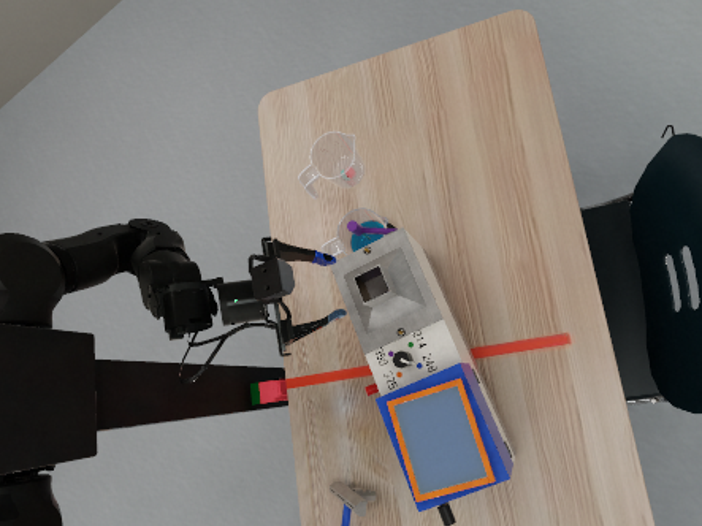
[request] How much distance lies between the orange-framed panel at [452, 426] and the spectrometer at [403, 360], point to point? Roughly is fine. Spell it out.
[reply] Five inches.
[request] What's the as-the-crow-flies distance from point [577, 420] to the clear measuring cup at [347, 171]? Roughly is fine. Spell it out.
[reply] Twenty-three inches.
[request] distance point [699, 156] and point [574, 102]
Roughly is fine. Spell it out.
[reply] Thirty-eight inches.
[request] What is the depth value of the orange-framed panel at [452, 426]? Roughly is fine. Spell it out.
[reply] Twenty-four inches.
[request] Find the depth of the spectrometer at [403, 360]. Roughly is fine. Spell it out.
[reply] Twenty-six inches.
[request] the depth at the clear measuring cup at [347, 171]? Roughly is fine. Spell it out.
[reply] Thirty-five inches.
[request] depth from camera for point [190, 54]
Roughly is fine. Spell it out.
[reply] Eighty-nine inches.
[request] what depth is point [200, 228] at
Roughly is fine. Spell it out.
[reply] Eighty-one inches.
